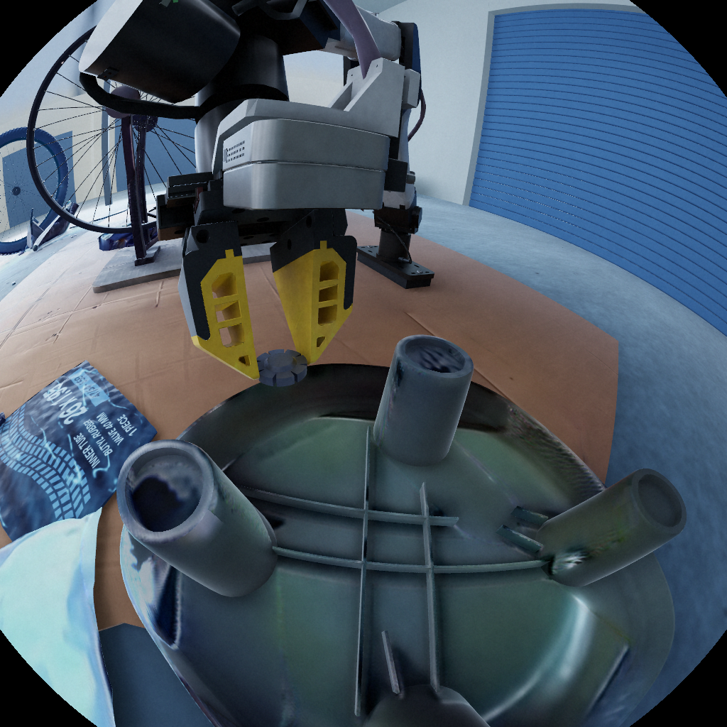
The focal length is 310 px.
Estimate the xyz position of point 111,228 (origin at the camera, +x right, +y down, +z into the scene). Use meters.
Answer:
(-0.588, -0.315, 0.509)

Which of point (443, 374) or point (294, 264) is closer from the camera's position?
point (294, 264)

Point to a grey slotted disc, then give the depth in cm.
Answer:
(272, 363), 15.7 cm

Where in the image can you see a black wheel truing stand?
(150, 268)

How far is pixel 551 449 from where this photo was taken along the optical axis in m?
0.233

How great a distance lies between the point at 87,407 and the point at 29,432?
8.4cm

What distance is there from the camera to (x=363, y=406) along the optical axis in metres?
0.298

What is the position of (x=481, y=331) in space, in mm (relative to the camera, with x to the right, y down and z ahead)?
(185, -49, 460)

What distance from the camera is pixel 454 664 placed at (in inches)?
4.58

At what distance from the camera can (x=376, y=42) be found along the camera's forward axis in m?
0.195

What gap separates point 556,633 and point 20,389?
625mm

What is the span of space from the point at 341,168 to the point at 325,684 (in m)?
0.231

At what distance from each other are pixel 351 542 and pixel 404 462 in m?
0.081

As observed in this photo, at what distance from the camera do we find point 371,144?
2.74 inches

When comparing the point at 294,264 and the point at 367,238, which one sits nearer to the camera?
the point at 294,264

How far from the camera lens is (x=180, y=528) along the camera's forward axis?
0.317 feet

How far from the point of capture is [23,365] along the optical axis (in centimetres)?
26.8

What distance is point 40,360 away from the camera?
286 mm
